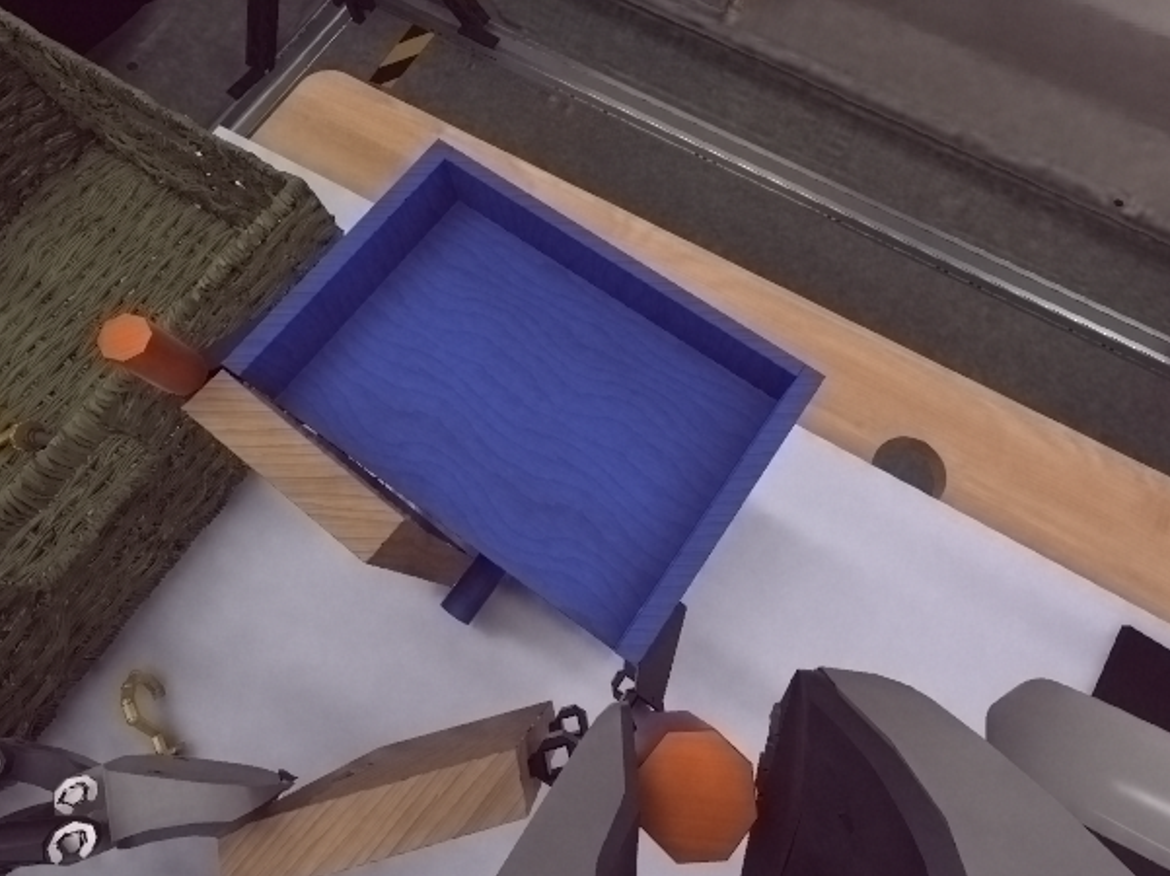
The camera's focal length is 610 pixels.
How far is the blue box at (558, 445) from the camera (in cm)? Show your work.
Actual span ≈ 16.9 cm
Edge pixels: (296, 285), (716, 543)
Span in pixels = sqrt((716 - 296)^2 + (543 - 285)^2) = 493 px
Depth = focal length * actual span / span in pixels = 610 * 16.9 / 493 = 20.9 cm
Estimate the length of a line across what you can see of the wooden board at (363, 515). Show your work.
Actual span ≈ 13.5 cm
Edge pixels: (205, 385), (451, 587)
Span in pixels = sqrt((451 - 205)^2 + (587 - 385)^2) = 318 px
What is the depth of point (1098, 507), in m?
0.40
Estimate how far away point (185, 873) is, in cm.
32.3
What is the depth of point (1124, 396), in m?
1.07
